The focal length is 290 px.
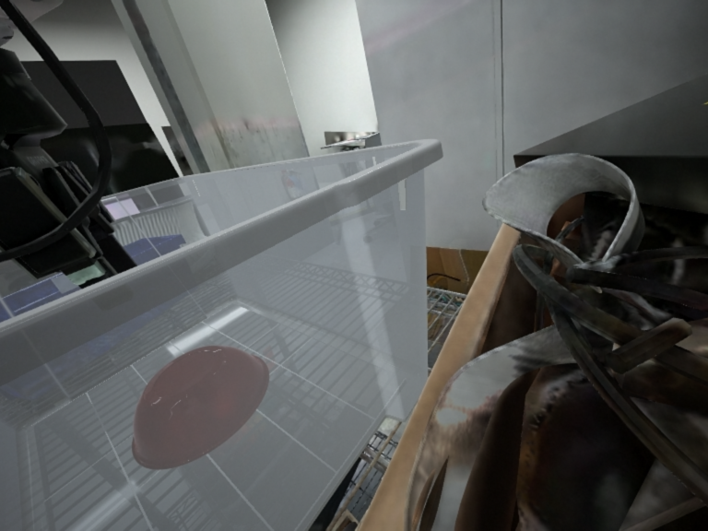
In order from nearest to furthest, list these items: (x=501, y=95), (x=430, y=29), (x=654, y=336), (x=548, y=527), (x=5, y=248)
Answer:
(x=654, y=336), (x=548, y=527), (x=5, y=248), (x=501, y=95), (x=430, y=29)

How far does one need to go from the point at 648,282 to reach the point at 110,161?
25.1 cm

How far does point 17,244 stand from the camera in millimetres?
188

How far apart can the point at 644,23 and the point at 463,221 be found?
25.38 inches

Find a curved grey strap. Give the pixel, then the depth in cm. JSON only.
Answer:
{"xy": [537, 180], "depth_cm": 11.0}

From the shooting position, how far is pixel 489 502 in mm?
122

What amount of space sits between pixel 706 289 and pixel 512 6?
900 millimetres

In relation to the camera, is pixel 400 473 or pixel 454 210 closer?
pixel 400 473

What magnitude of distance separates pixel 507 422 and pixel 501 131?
918 mm

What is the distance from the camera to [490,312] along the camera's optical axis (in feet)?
0.379

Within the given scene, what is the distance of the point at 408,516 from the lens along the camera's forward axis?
6.3cm

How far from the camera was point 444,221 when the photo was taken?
1.129 m

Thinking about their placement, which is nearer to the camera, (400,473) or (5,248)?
(400,473)

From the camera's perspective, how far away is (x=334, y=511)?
74.8 centimetres

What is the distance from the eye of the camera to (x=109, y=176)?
17.9 centimetres

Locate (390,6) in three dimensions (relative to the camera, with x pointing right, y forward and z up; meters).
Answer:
(0.131, 0.909, 0.811)

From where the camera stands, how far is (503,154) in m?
0.862

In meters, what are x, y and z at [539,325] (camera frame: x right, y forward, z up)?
(0.088, 0.127, -0.028)
